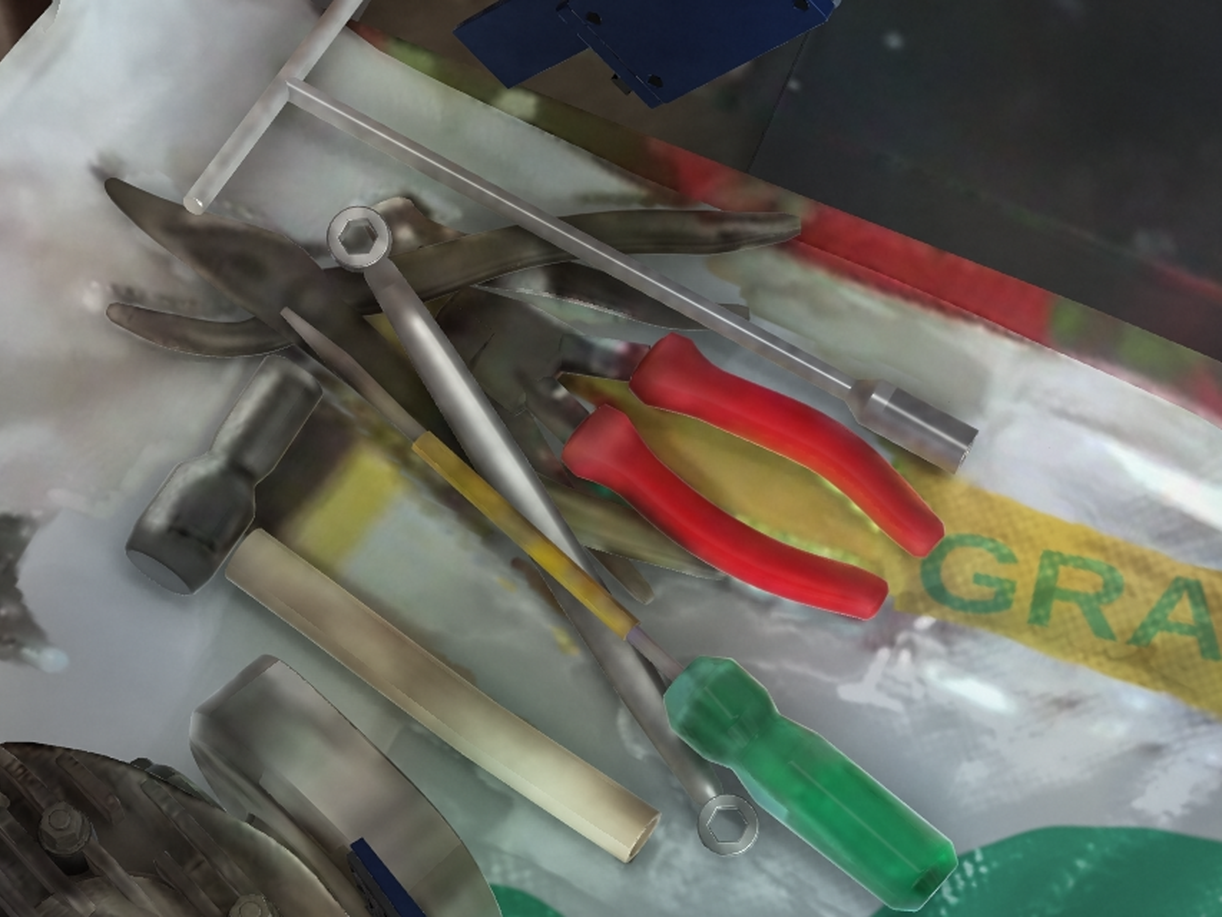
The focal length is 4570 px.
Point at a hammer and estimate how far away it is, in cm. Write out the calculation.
Pixel: (492, 751)
Edges: (235, 551), (645, 842)
Size in pixels = sqrt((645 - 235)**2 + (842 - 551)**2) = 503 px
Real size ~ 16.2 cm
Distance = focal length * real size / size in pixels = 4570 * 16.2 / 503 = 147.2 cm
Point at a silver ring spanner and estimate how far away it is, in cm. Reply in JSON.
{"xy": [427, 343], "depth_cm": 148.0}
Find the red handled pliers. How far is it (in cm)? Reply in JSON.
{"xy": [599, 449], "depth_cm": 147.2}
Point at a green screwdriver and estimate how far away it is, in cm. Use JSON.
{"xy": [850, 804], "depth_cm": 142.1}
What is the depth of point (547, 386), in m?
1.49
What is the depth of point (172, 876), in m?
1.29
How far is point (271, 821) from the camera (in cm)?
135.9
